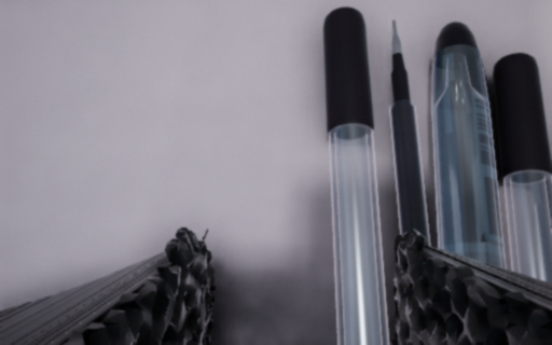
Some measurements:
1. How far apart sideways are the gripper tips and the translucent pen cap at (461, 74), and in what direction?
Right by 34 mm.
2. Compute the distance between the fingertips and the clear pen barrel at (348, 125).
31 mm.
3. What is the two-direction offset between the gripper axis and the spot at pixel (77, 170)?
Left by 43 mm / up by 14 mm.
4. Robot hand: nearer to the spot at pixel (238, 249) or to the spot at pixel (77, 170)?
The spot at pixel (238, 249).
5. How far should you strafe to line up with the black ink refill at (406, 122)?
Right by 23 mm.
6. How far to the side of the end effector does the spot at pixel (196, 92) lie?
Left by 21 mm.
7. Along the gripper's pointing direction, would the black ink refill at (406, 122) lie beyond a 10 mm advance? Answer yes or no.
Yes.
